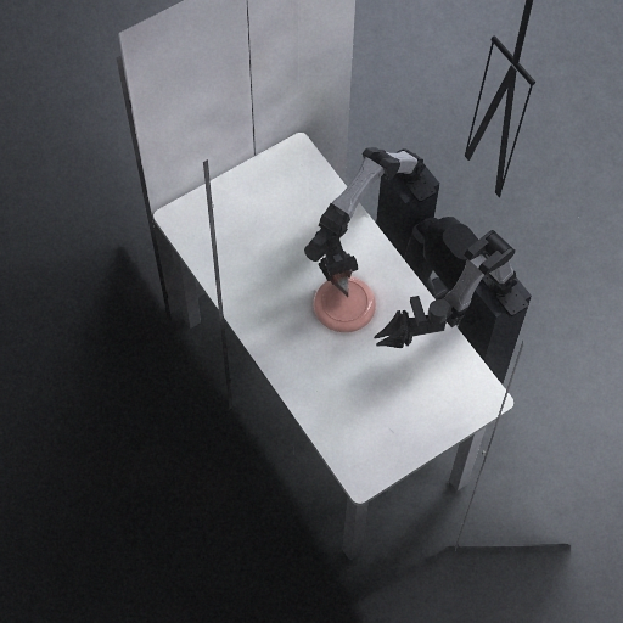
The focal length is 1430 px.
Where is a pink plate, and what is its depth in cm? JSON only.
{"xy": [341, 309], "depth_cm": 449.4}
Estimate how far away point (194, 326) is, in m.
5.324
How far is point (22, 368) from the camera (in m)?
5.242
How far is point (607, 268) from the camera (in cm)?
545.1
